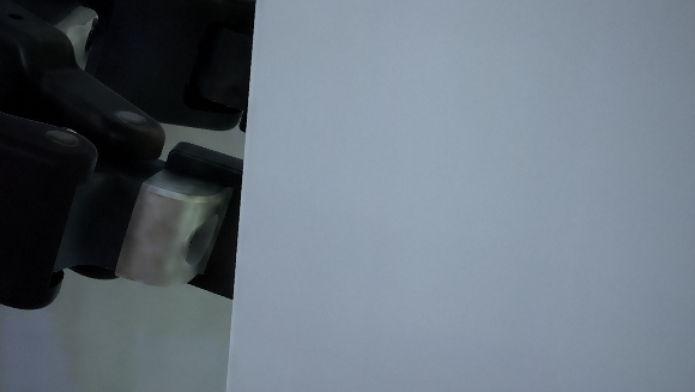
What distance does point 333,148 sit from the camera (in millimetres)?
344

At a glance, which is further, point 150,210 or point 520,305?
point 150,210

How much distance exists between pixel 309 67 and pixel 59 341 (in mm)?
354

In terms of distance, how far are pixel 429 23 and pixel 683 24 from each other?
33mm

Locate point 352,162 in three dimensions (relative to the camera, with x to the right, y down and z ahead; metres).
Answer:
(0.001, -0.004, 0.344)

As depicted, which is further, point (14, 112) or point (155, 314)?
point (155, 314)

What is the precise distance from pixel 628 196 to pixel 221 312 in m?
0.363

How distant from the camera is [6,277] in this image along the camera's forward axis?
0.398m

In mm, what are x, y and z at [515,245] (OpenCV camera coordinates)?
(22, 6, 342)

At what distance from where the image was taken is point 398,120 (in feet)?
1.117

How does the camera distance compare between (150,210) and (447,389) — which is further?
(150,210)

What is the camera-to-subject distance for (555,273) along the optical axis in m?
0.341

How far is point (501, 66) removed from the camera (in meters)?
0.335

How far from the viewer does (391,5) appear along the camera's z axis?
33.6 centimetres

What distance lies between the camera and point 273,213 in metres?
0.350

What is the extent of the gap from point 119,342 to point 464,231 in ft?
1.162

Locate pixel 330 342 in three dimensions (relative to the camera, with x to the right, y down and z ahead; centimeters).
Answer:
(-0.2, 2.0, 35.3)

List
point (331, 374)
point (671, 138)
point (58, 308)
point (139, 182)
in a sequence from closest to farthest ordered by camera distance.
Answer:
1. point (671, 138)
2. point (331, 374)
3. point (139, 182)
4. point (58, 308)

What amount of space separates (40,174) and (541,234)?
0.292 ft

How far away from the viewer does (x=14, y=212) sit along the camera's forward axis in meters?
0.395

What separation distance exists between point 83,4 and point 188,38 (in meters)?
0.025

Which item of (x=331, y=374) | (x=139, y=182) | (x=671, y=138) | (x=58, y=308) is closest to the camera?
(x=671, y=138)

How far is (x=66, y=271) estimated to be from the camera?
0.677 m
